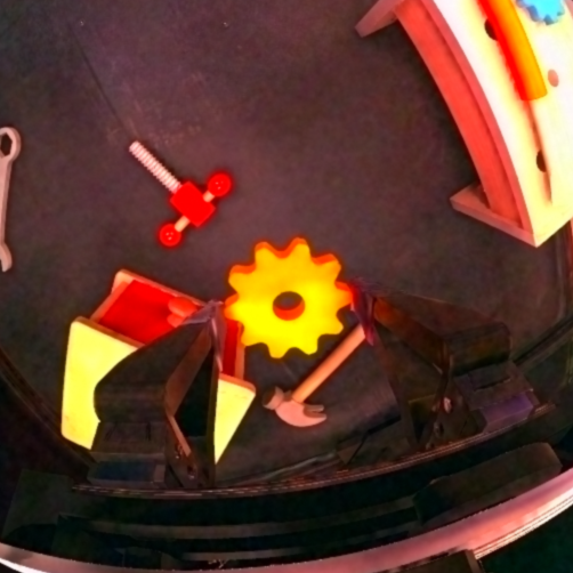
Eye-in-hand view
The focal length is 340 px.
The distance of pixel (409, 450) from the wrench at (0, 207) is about 555 mm.
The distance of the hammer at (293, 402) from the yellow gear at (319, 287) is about 262 mm.
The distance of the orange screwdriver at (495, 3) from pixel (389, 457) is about 472 mm.
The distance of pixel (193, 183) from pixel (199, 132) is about 46 mm.
